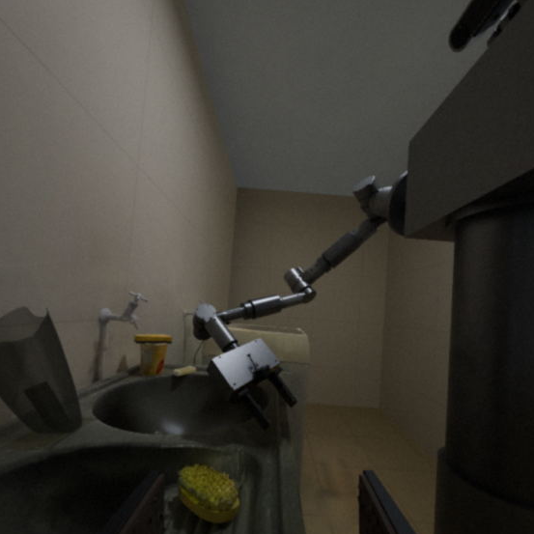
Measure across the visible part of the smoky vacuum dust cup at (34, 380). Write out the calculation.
Actual size ≈ 24.1 cm
Endpoints: (2, 316), (60, 433)
Size in the image = √((60 - 2)² + (433 - 316)²) = 131 px
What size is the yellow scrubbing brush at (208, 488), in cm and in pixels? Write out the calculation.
Actual size ≈ 7.7 cm
Endpoints: (208, 469), (208, 521)
Size in the image = 521 - 469 = 52 px
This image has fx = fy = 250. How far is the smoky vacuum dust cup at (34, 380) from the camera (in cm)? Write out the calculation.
Depth = focal length × actual size / size in the image = 250 × 24.1 / 131 = 46.0 cm
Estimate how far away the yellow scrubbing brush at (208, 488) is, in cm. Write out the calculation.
Depth = focal length × actual size / size in the image = 250 × 7.7 / 52 = 37.0 cm
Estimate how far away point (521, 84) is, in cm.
29.5
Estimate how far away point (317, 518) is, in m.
1.300
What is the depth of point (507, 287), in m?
0.337
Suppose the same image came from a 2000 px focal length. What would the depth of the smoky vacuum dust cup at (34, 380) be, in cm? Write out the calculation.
Depth = focal length × actual size / size in the image = 2000 × 24.1 / 131 = 367.9 cm
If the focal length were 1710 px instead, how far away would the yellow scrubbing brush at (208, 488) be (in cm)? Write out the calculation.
Depth = focal length × actual size / size in the image = 1710 × 7.7 / 52 = 253.2 cm
